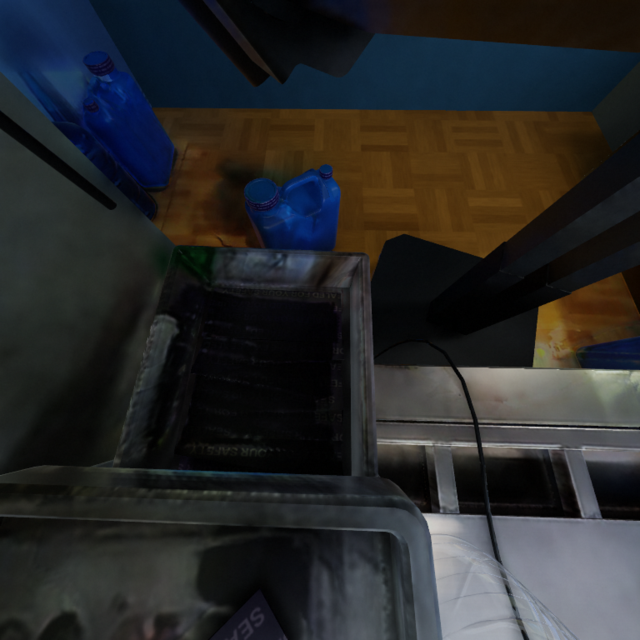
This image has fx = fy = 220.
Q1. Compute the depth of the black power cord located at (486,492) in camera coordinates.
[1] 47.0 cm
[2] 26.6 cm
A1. 2

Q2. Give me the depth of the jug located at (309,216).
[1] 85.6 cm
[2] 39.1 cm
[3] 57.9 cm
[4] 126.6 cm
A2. 1

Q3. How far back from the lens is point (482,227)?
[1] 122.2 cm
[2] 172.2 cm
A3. 1

